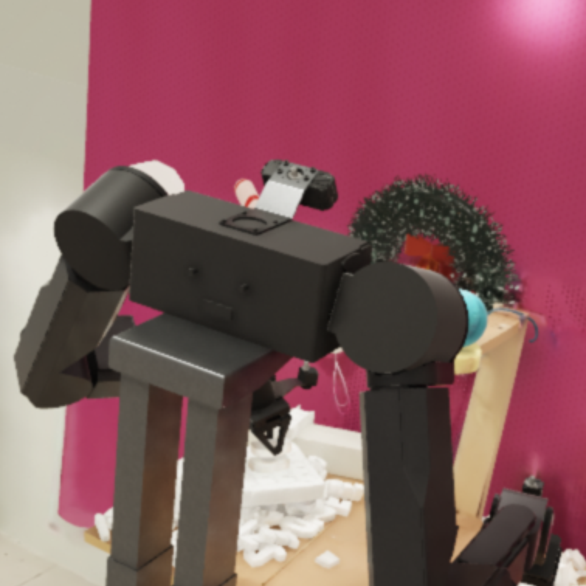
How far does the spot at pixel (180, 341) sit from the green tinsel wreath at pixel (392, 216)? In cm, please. Taking depth into account, the green tinsel wreath at pixel (392, 216) and the spot at pixel (180, 341) are 85 cm apart.
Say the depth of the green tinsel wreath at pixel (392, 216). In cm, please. From the lens, the green tinsel wreath at pixel (392, 216) is about 229 cm away.
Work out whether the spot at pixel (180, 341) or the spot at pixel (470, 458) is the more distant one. Looking at the spot at pixel (180, 341) and the spot at pixel (470, 458), the one further back is the spot at pixel (470, 458).
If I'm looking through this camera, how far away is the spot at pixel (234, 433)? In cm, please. Seen from the camera, the spot at pixel (234, 433) lies at a depth of 152 cm.
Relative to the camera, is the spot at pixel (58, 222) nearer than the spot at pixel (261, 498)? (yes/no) Yes.
